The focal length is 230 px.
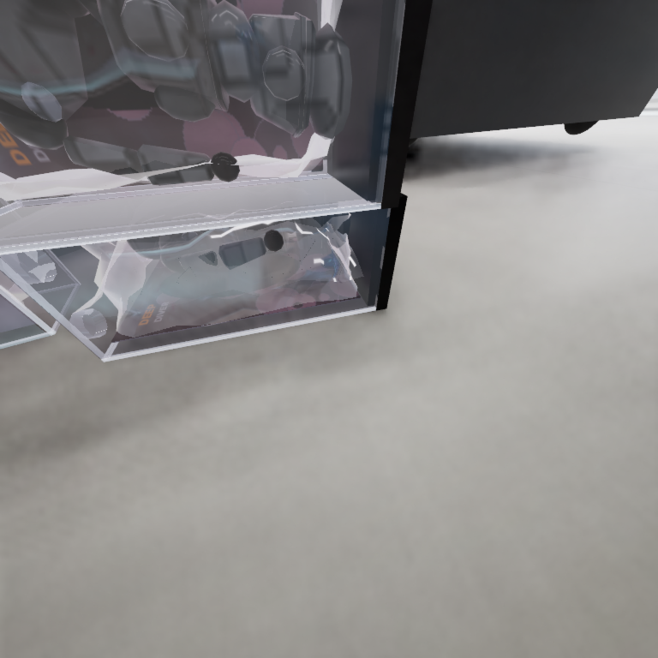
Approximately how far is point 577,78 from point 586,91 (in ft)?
0.118

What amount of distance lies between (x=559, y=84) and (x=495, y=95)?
0.354 feet

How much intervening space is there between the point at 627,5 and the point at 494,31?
0.201m

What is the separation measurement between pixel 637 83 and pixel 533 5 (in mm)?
291

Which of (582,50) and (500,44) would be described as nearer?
(500,44)

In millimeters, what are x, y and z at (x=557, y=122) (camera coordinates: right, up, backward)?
(316, 285, -318)

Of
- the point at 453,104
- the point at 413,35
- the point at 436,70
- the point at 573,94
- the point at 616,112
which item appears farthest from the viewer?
the point at 616,112

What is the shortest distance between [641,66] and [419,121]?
0.385 metres

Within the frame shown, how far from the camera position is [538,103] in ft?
0.937

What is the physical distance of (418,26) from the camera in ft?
0.142

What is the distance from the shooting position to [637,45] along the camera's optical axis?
29.7 centimetres

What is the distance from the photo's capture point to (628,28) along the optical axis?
27.6 centimetres

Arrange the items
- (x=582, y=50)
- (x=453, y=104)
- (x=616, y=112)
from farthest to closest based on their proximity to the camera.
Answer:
(x=616, y=112) → (x=582, y=50) → (x=453, y=104)

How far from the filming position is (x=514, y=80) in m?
0.254

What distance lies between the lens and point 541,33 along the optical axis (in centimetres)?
23.6

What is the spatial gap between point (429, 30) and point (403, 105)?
26.0 centimetres

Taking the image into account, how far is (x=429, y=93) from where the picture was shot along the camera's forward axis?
8.87 inches

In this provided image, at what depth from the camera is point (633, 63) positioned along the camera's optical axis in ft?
1.025

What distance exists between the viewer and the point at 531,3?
21.6 centimetres

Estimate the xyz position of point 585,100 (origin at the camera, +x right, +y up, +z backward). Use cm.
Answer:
(35.2, 31.3, -31.6)

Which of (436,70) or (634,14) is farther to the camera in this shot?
(634,14)

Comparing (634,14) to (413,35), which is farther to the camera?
(634,14)

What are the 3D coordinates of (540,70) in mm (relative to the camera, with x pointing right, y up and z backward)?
(239, 292, -260)
